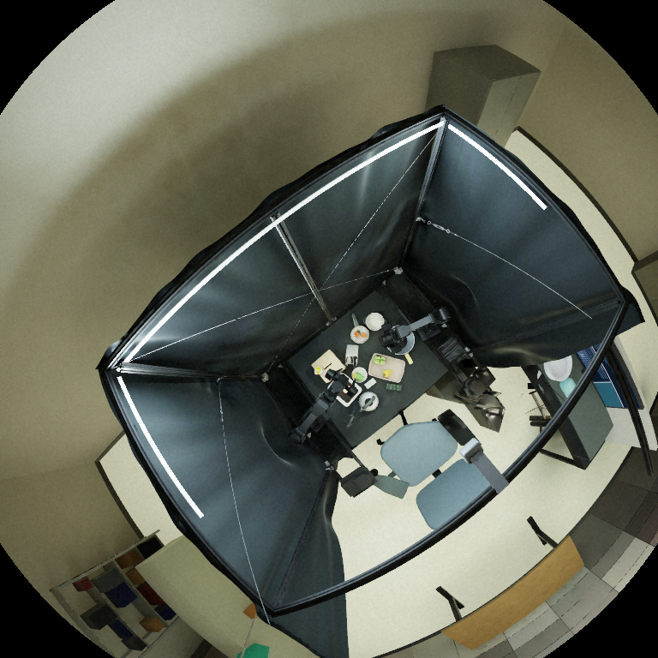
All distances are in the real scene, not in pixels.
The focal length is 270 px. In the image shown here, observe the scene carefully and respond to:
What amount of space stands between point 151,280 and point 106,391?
1.068m

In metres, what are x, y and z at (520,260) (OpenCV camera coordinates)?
(0.692, -0.246, 0.787)

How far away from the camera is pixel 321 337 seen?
179.5cm

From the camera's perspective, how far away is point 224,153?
1041 millimetres

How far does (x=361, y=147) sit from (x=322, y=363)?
4.213 feet

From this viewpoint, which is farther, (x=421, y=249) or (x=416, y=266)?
(x=416, y=266)

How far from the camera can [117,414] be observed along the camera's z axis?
0.503 m

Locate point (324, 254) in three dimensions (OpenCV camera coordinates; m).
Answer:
(-0.017, -0.268, 0.941)

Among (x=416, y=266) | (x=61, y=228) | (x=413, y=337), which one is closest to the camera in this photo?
(x=61, y=228)

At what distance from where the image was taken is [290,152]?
129.6cm

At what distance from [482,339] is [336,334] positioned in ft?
3.058

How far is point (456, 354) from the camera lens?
1.671 meters

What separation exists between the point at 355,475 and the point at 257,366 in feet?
3.099

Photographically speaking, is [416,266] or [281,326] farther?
[416,266]

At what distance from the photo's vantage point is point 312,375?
1757mm

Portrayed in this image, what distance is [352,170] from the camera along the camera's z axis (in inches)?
22.81

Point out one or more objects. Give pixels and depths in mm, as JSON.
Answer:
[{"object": "beige toy tray", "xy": [397, 368], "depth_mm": 1697}]

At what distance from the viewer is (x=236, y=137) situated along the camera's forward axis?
100.2 centimetres
